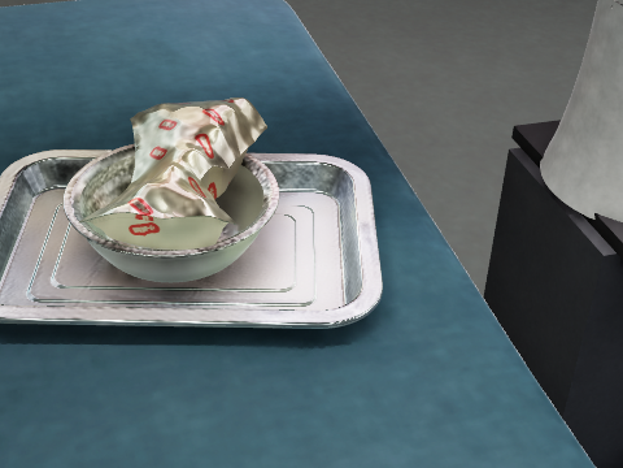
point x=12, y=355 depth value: 545 mm
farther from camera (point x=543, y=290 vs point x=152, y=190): point x=543, y=290
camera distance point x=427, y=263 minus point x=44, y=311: 82 mm
